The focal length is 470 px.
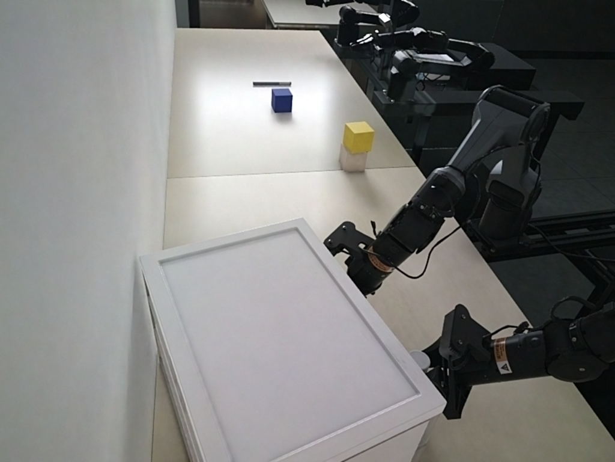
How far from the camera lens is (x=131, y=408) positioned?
530 millimetres

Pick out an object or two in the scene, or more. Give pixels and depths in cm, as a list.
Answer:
- blue cube (284, 101): 153.7 cm
- white cabinet (280, 332): 55.1 cm
- pale pinkish cube (360, 164): 129.0 cm
- yellow cube (364, 133): 122.8 cm

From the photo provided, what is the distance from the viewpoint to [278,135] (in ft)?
4.70

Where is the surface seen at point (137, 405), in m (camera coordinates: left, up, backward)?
(0.207, -0.213, -0.569)

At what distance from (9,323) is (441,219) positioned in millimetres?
575

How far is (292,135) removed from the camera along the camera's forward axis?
1.44 meters

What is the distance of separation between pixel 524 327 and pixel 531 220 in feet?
1.81

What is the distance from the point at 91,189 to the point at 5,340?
0.21 meters

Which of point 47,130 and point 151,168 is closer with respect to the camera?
point 47,130

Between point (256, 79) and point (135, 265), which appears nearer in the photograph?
point (135, 265)

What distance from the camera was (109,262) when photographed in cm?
46.5

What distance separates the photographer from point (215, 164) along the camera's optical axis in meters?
1.27

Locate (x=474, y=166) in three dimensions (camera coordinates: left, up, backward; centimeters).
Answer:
(-25.0, 9.7, -70.2)

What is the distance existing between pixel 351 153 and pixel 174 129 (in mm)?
550

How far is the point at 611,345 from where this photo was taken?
0.53 m

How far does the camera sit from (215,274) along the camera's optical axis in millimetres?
618

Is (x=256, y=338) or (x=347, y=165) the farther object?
(x=347, y=165)

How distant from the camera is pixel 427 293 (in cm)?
94.8
